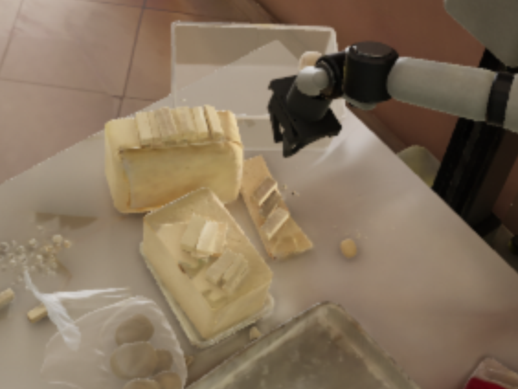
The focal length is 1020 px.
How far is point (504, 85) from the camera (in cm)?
116.8
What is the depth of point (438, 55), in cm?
228.3
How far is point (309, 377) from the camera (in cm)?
137.7
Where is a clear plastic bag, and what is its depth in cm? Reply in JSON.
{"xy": [92, 325], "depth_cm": 128.6}
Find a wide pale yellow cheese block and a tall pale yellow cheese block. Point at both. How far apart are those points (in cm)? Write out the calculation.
Wide pale yellow cheese block: at (213, 312), depth ≈ 133.3 cm
Tall pale yellow cheese block: at (158, 180), depth ≈ 143.8 cm
Difference across the image ≈ 19.2 cm
Depth difference = 143.8 − 133.3 = 10.5 cm
Straight-line distance = √(difference across the image² + depth difference²) = √(19.2² + 10.5²) = 21.9 cm
